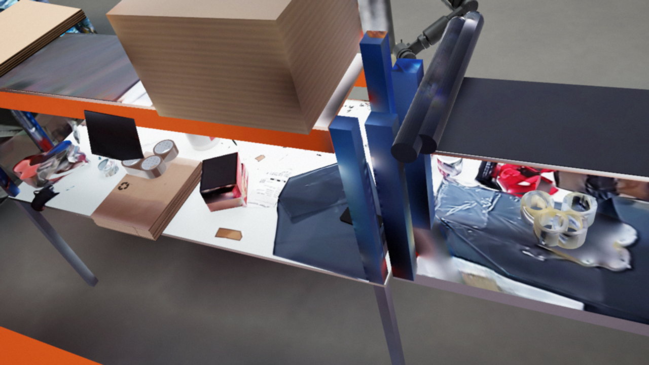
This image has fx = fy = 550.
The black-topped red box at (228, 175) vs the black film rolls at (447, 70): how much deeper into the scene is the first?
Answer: around 0.71 m
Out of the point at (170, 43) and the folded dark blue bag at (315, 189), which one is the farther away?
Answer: the folded dark blue bag at (315, 189)
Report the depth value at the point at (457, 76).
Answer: around 1.41 m
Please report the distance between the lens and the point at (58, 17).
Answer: around 2.06 m
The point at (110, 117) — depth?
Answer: around 1.69 m
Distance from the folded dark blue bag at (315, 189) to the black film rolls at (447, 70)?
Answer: around 0.88 m
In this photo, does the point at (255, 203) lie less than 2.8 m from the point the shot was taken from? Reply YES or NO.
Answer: YES
